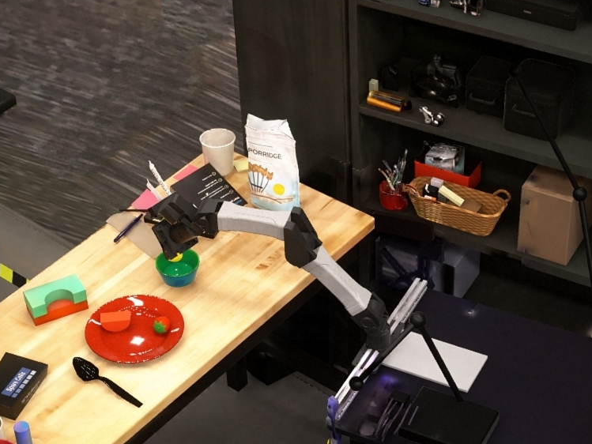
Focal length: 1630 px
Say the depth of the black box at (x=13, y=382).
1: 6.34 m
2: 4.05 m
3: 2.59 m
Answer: 2
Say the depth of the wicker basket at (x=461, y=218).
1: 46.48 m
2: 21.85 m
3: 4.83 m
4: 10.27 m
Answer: 3
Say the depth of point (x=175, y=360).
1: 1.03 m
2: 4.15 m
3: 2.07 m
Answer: 2
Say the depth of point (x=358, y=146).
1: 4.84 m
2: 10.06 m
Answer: 1
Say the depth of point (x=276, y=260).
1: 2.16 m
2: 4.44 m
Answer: 2
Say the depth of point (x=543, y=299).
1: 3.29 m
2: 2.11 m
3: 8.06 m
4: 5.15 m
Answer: 4
